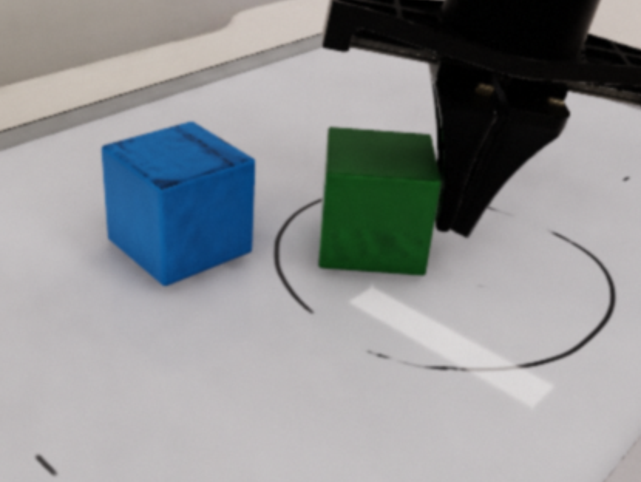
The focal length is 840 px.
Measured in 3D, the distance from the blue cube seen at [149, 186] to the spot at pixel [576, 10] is 17 centimeters.
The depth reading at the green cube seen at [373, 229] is 36 centimeters.
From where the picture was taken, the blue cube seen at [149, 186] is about 33 centimeters away.
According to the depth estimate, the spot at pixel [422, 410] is 30 centimeters from the camera.
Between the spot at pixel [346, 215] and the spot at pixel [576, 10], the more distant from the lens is the spot at pixel [346, 215].
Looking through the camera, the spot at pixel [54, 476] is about 27 centimeters away.
